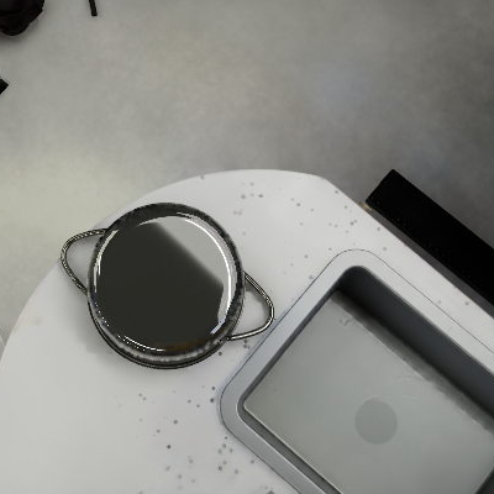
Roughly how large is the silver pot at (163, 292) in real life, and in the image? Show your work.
True size ≈ 13.5 cm
Edges: (132, 209), (203, 360)
Size in pixels = sqrt((203 - 132)^2 + (360 - 209)^2) = 167 px
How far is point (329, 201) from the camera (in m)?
0.573
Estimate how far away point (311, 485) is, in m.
0.527
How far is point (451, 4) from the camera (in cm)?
123.2
